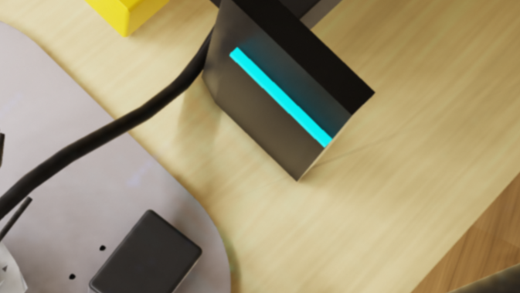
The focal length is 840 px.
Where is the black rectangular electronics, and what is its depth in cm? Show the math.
Position in the image: (281, 113)
Endpoints: (215, 22), (336, 137)
Apparent size = √((336 - 215)² + (137 - 22)²) = 167 px
True size ≈ 14.9 cm
Distance = focal length × true size / apparent size = 840 × 14.9 / 167 = 74.9 cm
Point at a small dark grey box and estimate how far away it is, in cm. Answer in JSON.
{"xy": [150, 282], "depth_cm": 75.2}
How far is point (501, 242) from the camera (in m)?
1.860
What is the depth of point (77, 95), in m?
0.846
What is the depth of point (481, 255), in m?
1.845
